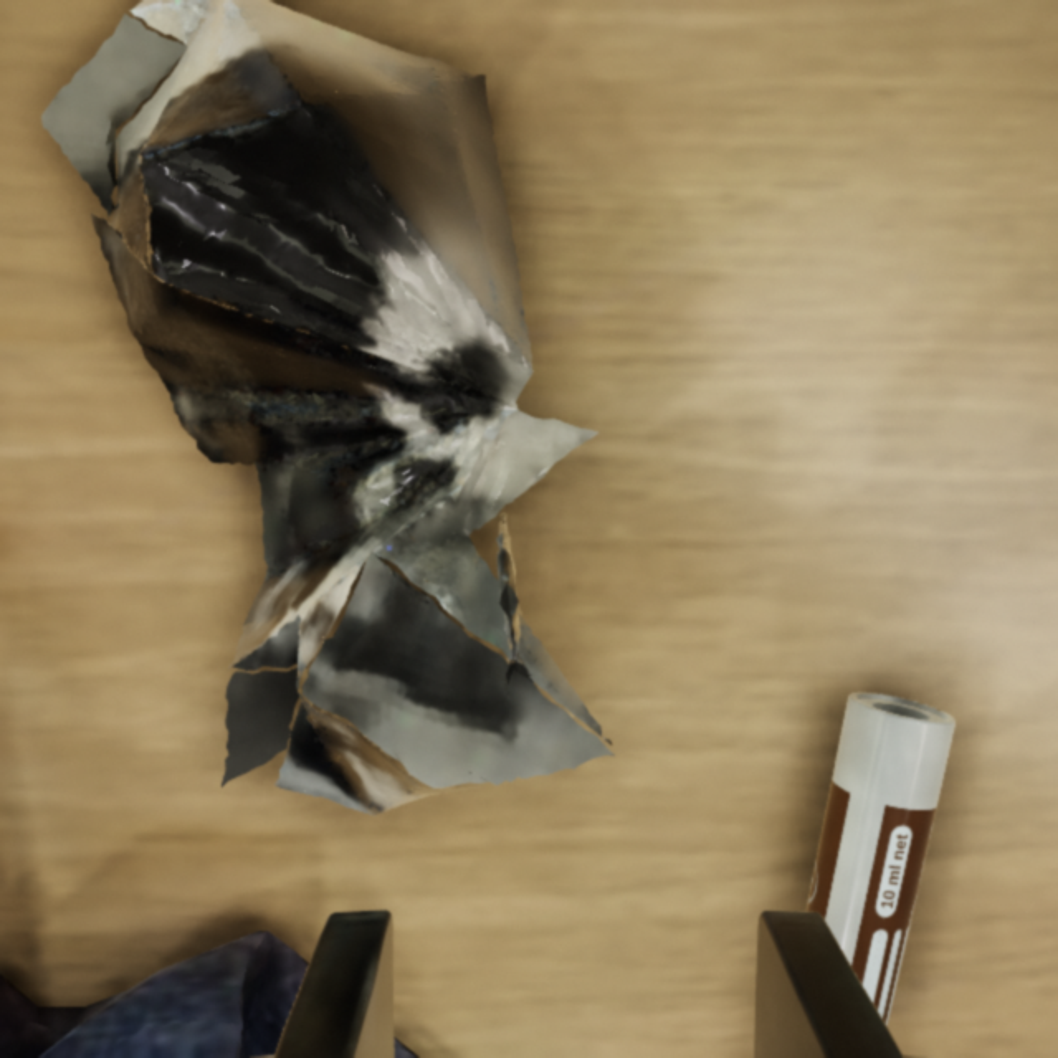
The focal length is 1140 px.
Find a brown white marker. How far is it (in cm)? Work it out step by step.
Pixel: (873, 865)
Opposite edges: (818, 845), (923, 868)
Size in the image = sqrt((923 - 818)**2 + (868 - 845)**2) = 107 px
Actual size ~ 1.8 cm
Distance from the camera = focal length * actual size / size in the image = 1140 * 1.8 / 107 = 19.2 cm
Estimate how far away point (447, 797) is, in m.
0.208
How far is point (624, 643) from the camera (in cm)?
20.5
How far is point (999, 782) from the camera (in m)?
0.210
